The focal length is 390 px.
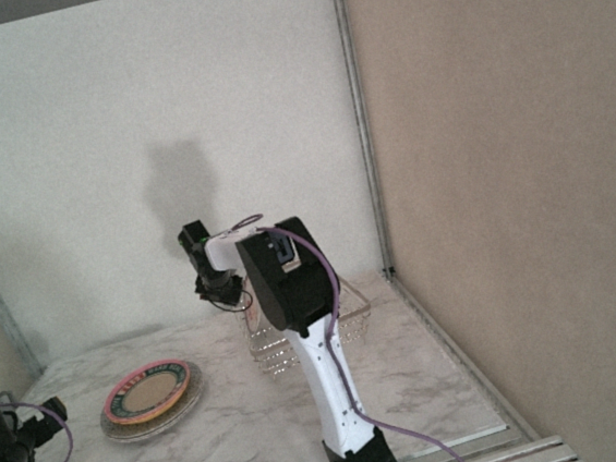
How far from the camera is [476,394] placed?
0.76 m

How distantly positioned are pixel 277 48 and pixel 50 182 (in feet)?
2.44

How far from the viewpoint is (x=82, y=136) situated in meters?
1.08

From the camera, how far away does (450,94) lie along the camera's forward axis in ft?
2.27

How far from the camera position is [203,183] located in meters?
1.18

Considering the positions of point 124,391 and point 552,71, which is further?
point 124,391

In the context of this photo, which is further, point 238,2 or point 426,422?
point 238,2

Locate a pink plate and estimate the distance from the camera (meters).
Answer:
[108,413], 0.863 meters

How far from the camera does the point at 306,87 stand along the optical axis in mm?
1146

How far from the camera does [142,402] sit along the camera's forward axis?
88.5 centimetres

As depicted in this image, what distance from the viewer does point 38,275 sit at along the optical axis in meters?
1.17

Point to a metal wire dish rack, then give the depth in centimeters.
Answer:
(272,345), 86.4 centimeters

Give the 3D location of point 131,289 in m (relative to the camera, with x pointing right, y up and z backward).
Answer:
(-0.562, -0.186, -1.234)

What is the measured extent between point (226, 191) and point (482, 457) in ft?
2.98

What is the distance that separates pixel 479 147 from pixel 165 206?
2.896ft

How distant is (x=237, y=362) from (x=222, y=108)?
703 mm

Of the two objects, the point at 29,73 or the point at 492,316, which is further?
the point at 29,73

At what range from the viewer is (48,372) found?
3.934 ft

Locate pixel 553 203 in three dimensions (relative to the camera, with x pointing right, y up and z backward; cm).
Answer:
(31.6, 3.5, -52.1)
